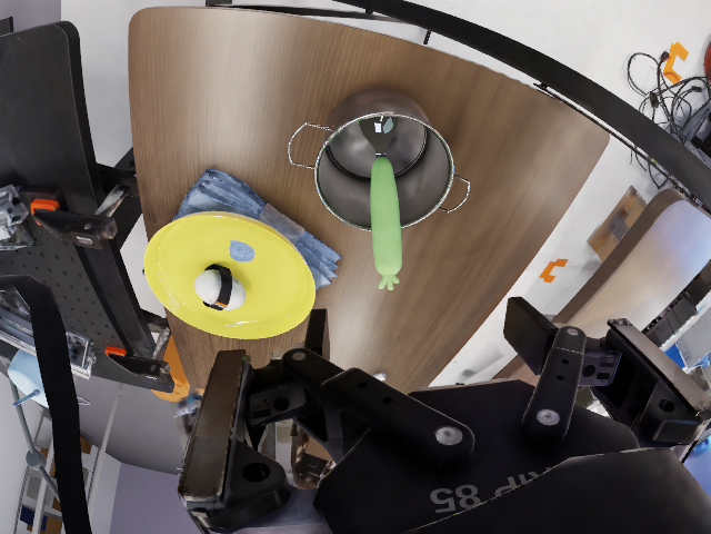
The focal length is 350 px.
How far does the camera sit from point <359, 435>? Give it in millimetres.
94

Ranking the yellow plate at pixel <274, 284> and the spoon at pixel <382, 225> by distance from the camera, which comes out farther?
yellow plate

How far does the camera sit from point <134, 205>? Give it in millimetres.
488

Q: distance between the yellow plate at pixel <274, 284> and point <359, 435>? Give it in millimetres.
281

